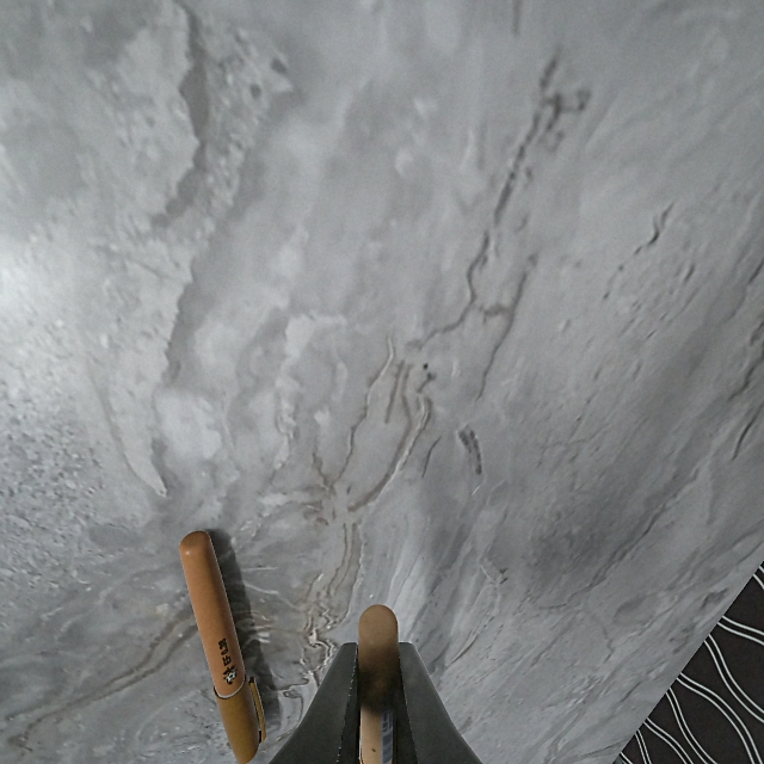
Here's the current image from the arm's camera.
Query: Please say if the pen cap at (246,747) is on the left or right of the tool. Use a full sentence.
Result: Measured against the claw, the pen cap at (246,747) lies left.
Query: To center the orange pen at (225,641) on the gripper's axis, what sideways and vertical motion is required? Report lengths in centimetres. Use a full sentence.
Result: To center the orange pen at (225,641) on the tool axis, the gripper moves 5.7 centimetres left and 2.0 centimetres down.
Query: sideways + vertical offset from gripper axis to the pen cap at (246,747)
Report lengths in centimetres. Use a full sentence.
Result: In the gripper's frame, pointing the fingers straight at the pen cap at (246,747) calls for a shift of 6.0 centimetres left and 9.1 centimetres down.
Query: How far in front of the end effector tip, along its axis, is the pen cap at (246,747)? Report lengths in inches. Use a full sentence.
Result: Only counting the approach direction, the pen cap at (246,747) is forward of the fingertip plane by 2.2 inches.
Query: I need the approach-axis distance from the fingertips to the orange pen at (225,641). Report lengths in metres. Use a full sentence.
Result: The axial distance from the jaws to the orange pen at (225,641) is 0.033 metres.
